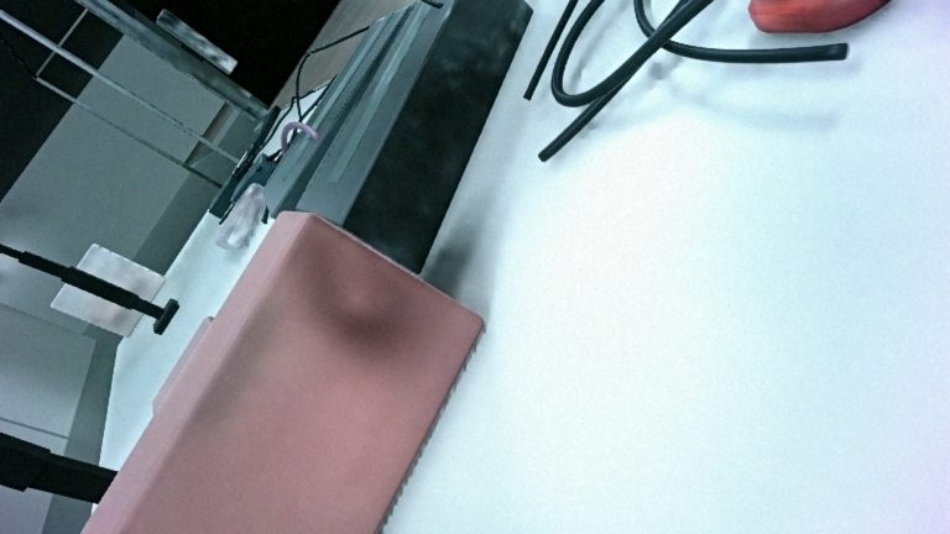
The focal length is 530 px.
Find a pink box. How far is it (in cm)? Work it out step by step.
Position in the image: (290, 340)
Edge pixels: (184, 364), (395, 496)
Span in pixels = √((395 − 184)² + (496 − 364)²) = 249 px
Physical span ≈ 10.6 cm
Depth = focal length × physical span ÷ span in pixels = 530 × 10.6 ÷ 249 = 22.6 cm
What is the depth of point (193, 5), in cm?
143.5
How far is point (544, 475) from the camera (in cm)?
18.9
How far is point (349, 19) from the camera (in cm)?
122.8
